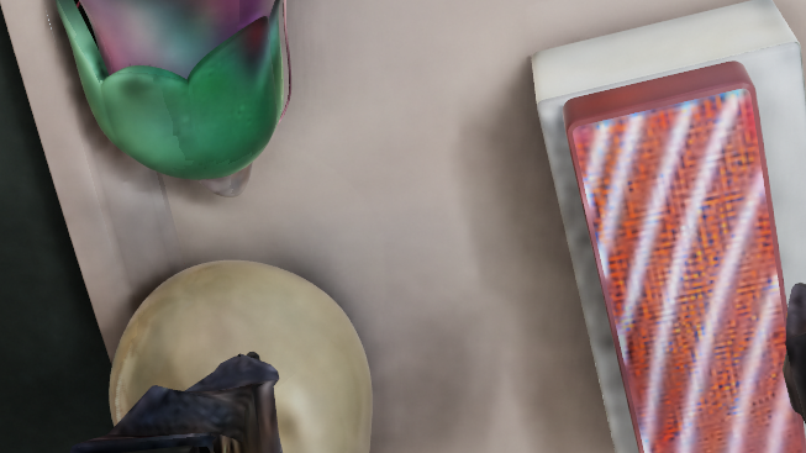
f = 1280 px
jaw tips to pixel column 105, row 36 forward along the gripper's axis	4.3 centimetres
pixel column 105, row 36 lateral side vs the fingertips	left
